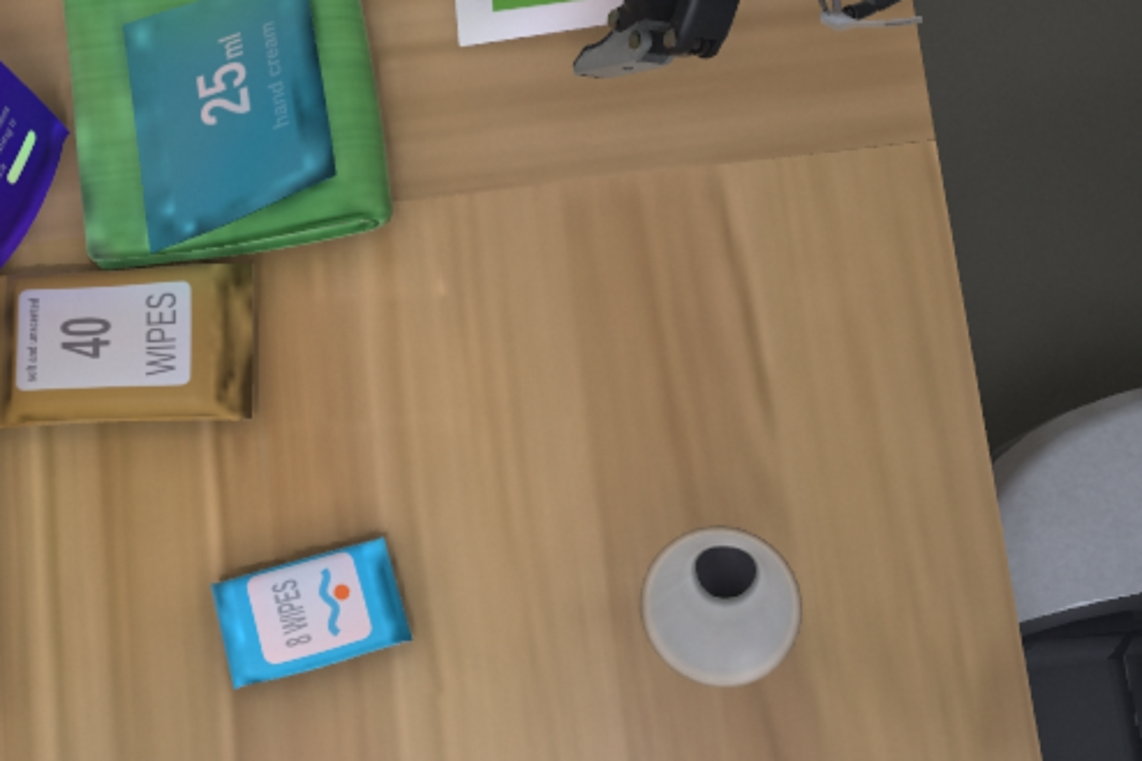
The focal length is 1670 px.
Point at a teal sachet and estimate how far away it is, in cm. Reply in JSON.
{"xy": [232, 89], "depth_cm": 80.9}
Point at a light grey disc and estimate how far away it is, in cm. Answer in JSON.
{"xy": [696, 579], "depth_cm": 77.1}
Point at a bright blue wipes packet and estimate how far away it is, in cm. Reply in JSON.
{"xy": [292, 621], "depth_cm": 76.7}
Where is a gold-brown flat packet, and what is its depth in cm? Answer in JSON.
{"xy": [33, 375], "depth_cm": 79.1}
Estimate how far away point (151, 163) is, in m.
0.81
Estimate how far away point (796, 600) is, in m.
0.77
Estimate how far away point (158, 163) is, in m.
0.81
